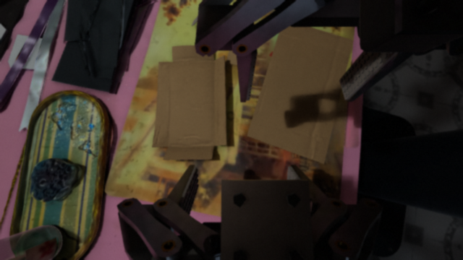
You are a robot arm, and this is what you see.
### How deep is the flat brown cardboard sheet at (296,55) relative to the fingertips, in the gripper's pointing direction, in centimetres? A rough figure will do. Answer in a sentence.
Along the tool axis, the flat brown cardboard sheet at (296,55) sits beyond the tool tip by 15 centimetres.

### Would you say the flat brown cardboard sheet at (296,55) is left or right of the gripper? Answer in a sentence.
With respect to the fingers, the flat brown cardboard sheet at (296,55) is located on the right.

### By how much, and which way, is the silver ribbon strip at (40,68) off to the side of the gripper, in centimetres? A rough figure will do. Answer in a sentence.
The horizontal offset in the image from the tool tip to the silver ribbon strip at (40,68) is 31 centimetres to the left.

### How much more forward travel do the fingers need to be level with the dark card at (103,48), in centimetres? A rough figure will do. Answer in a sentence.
Measured along the approach axis, the fingertips are short of the dark card at (103,48) by 14 centimetres.

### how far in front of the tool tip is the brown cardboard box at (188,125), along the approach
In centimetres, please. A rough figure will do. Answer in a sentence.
Counting only the direction the gripper points, the brown cardboard box at (188,125) is ahead of the jaw tips by 10 centimetres.

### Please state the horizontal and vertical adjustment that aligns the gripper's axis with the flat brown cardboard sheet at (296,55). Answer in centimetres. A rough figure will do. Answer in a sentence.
The in-plane displacement from the gripper axis to the flat brown cardboard sheet at (296,55) amounts to 9 centimetres to the right and 13 centimetres up.

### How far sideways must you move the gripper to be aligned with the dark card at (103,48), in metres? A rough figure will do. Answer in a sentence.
To be in line with the dark card at (103,48), the fingertips should slide 0.21 metres to the left.

